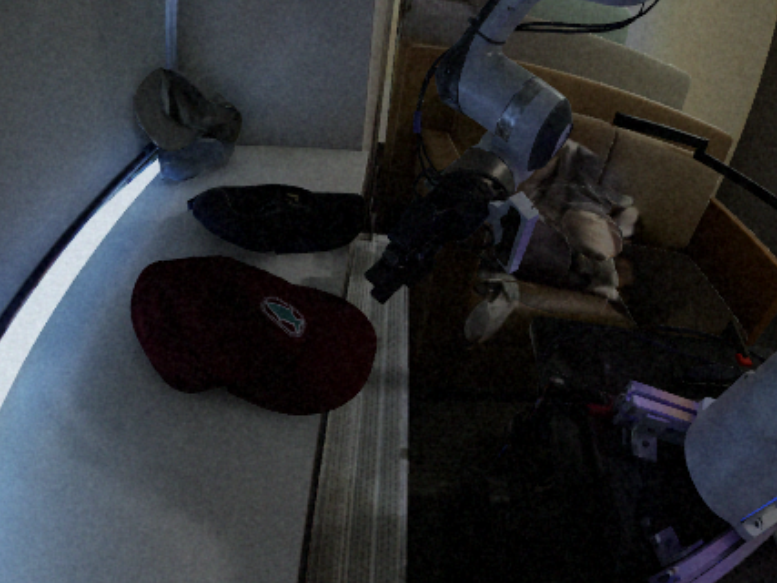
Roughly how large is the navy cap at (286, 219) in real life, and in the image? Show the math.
Physical size ~ 24.7 cm
Opposite edges: (196, 219), (365, 219)
Size in the image = 365 - 196 = 169 px
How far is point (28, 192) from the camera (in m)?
0.366
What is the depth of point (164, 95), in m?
0.704
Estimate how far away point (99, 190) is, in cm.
55.5
